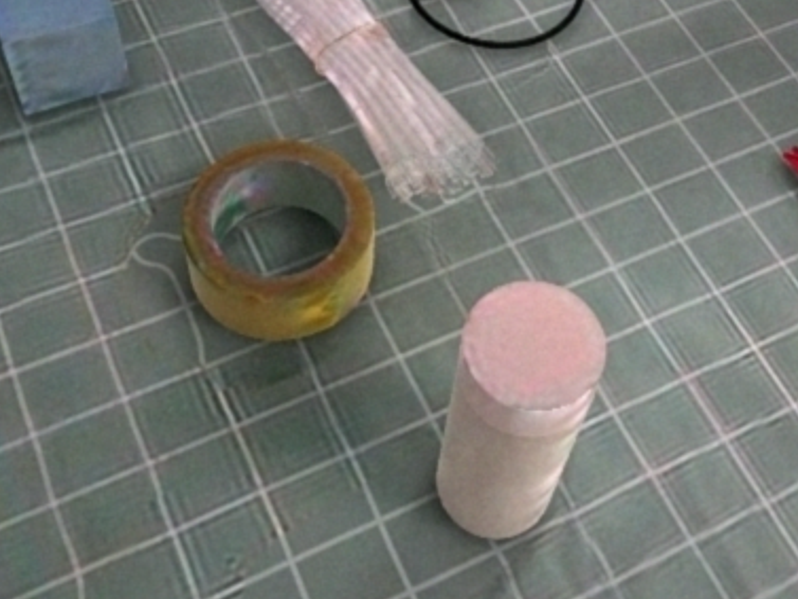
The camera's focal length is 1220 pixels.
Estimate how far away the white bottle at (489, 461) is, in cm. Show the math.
Real size ≈ 5.6 cm
Edge pixels: (442, 446), (556, 482)
Size in pixels = √((556 - 442)² + (482 - 446)²) = 120 px
Depth = focal length × real size / size in pixels = 1220 × 5.6 / 120 = 56.9 cm
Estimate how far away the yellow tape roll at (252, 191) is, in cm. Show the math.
Real size ≈ 11.4 cm
Edge pixels: (278, 139), (278, 340)
Size in pixels = 340 - 139 = 201 px
Depth = focal length × real size / size in pixels = 1220 × 11.4 / 201 = 69.2 cm
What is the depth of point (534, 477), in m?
0.55
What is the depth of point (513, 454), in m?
0.52
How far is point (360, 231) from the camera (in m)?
0.67
